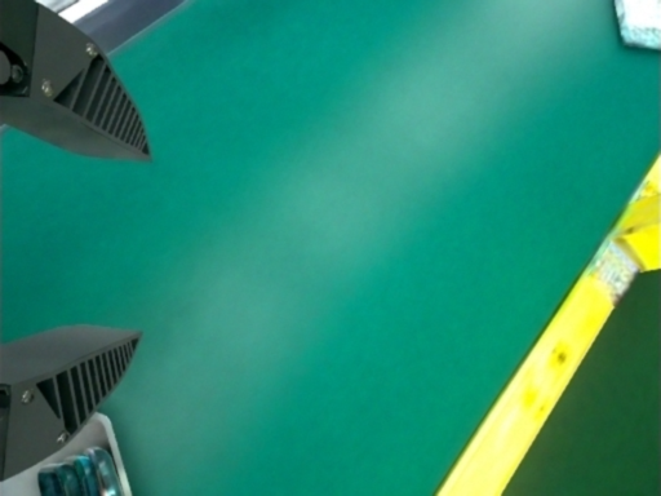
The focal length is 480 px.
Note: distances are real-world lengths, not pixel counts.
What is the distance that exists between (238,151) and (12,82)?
20.4cm

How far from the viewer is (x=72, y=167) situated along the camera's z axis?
284 millimetres

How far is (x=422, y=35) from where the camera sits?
372 millimetres

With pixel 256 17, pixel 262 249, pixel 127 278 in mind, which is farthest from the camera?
pixel 256 17

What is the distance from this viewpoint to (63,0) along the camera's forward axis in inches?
13.44

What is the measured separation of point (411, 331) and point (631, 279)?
186mm

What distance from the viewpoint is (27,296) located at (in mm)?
264

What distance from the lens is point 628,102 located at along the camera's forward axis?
41.4 centimetres

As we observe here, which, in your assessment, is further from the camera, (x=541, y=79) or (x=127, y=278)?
(x=541, y=79)

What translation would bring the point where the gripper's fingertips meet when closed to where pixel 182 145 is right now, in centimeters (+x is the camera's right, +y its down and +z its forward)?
(-1.6, -6.4, 12.5)

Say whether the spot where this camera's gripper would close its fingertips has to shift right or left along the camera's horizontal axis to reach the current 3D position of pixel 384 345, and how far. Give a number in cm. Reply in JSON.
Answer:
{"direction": "right", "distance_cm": 11.2}

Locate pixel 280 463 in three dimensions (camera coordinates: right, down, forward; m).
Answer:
(-0.029, 0.126, 0.281)

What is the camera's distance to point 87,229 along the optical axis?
279mm

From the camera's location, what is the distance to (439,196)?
346 mm

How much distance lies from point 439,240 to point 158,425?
21.4cm

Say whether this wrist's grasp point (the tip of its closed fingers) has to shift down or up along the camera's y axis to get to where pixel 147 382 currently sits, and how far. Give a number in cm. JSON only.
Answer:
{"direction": "down", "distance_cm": 7.8}

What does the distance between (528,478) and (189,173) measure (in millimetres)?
301

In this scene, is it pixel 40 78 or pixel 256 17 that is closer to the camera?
pixel 40 78

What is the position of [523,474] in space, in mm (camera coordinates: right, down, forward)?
(130, 152, 323)

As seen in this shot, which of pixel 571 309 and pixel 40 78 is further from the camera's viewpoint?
pixel 571 309

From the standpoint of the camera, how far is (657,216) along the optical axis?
0.338 m

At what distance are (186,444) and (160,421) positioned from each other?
0.064ft

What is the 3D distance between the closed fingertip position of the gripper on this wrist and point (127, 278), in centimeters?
11.0

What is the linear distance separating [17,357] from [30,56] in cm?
7.9

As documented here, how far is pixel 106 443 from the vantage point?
0.256 metres

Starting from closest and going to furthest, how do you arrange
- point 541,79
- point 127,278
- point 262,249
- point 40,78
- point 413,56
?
point 40,78 < point 127,278 < point 262,249 < point 413,56 < point 541,79

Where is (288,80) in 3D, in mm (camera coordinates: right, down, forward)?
(-29, -116, 333)
